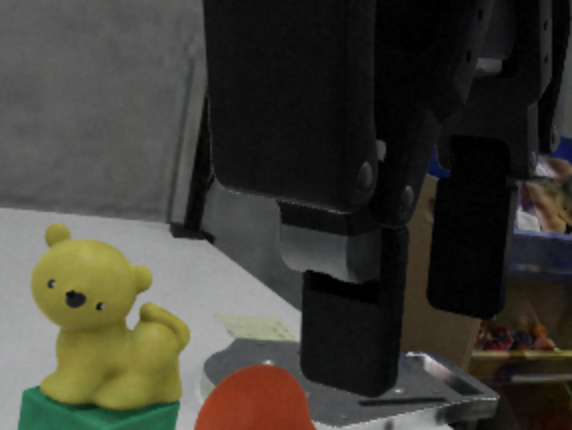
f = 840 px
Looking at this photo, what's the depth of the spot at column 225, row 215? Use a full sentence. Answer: From the viewpoint of this photo, the spot at column 225, row 215 is 1.49 m away.
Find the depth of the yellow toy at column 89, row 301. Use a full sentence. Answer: The depth of the yellow toy at column 89, row 301 is 0.41 m.
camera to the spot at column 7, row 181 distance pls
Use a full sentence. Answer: The distance from the camera to the spot at column 7, row 181 is 1.21 m.
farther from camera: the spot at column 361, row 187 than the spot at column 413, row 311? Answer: No.
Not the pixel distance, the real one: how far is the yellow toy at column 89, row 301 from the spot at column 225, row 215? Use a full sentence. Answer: The 3D distance between the yellow toy at column 89, row 301 and the spot at column 225, row 215 comes to 1.08 m.
